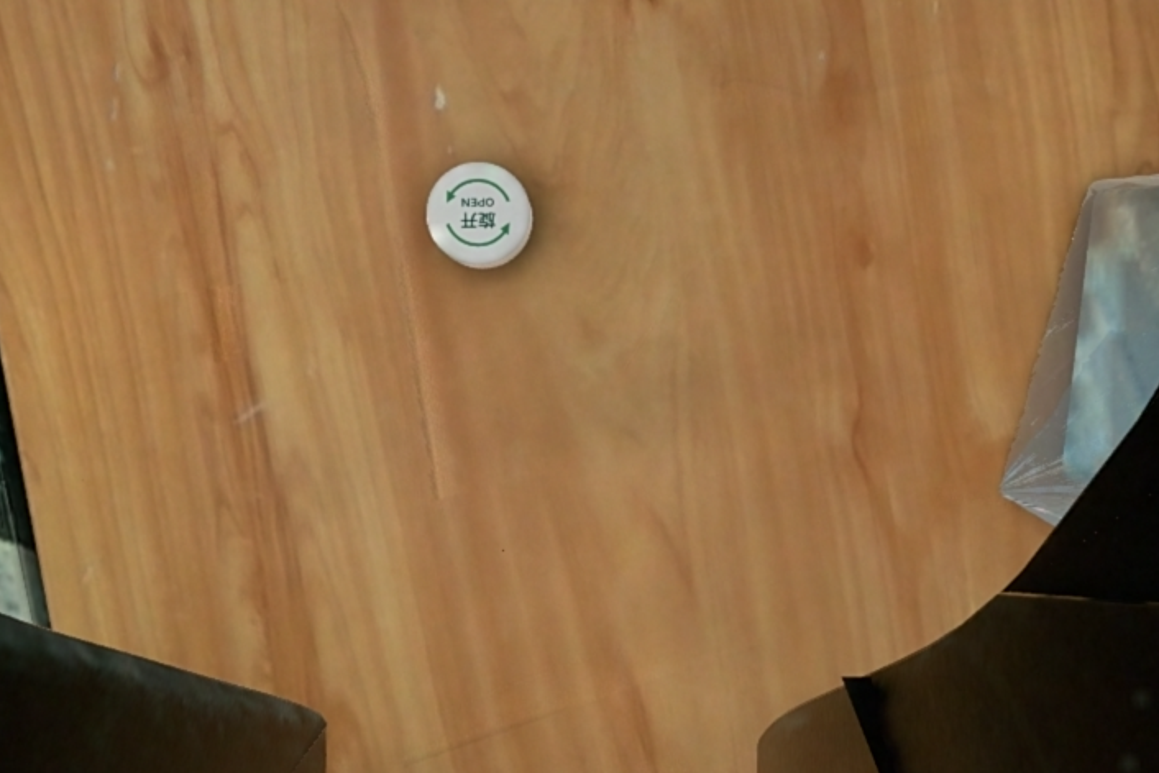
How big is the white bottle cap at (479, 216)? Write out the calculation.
Real size ~ 3.0 cm
Opposite edges: (479, 162), (479, 267)
Size in the image = 267 - 162 = 105 px
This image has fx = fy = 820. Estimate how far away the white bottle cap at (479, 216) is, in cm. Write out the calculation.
Distance from the camera = focal length * real size / size in the image = 820 * 3.0 / 105 = 23.4 cm
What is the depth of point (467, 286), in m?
0.25
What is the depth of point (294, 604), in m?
0.25
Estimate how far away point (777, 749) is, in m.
0.09
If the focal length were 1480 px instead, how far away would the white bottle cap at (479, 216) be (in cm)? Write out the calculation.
Distance from the camera = focal length * real size / size in the image = 1480 * 3.0 / 105 = 42.3 cm
